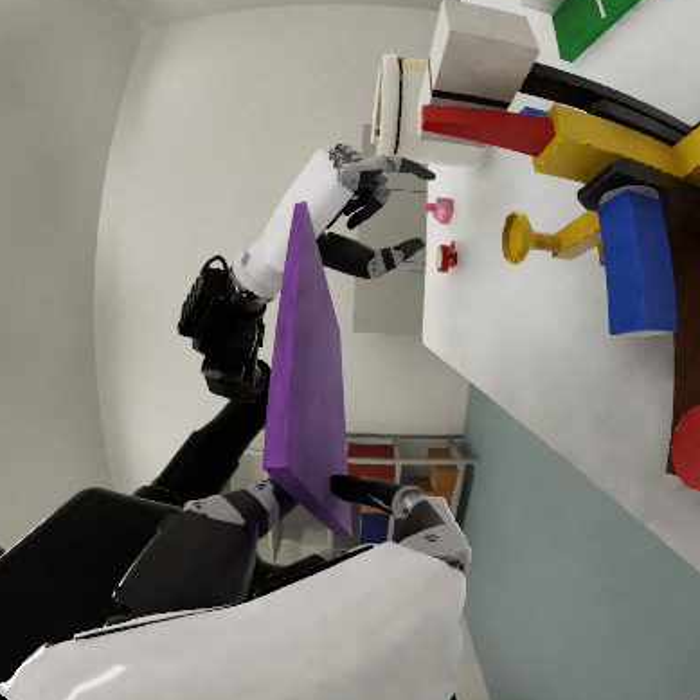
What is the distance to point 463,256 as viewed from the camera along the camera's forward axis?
453 mm

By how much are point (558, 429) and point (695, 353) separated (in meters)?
0.138

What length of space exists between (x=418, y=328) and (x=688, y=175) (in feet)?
6.200

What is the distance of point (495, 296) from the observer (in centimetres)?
33.9

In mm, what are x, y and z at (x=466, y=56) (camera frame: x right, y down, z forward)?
(27, -66, 58)

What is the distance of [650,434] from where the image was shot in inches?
4.85

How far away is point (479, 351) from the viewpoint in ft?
1.263

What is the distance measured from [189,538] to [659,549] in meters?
1.116

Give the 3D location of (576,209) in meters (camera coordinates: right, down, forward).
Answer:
(0.148, -0.089, 0.186)

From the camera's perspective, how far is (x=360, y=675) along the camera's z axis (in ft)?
0.150

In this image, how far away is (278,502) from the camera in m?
0.119

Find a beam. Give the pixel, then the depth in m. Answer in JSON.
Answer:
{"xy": [562, 135], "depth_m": 0.063}

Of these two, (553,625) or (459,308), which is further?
(553,625)

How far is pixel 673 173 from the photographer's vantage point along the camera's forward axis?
62 millimetres

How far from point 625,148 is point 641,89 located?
11.5 centimetres

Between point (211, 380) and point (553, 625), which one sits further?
point (553, 625)

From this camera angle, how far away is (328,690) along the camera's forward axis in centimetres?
4.1

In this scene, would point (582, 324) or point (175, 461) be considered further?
point (175, 461)

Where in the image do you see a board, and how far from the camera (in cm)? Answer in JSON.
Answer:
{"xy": [303, 416], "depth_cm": 11.7}
